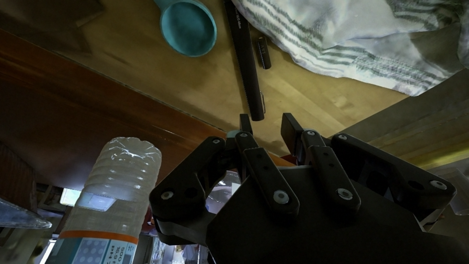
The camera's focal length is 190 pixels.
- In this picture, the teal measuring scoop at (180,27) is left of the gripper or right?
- Left
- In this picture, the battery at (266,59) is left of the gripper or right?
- Right
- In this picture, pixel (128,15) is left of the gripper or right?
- Left
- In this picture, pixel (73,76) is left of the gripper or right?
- Left
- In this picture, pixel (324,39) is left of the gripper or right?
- Right
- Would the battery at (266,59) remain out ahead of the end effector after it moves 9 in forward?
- No
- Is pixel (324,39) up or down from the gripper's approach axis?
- Up
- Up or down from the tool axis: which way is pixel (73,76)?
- Up
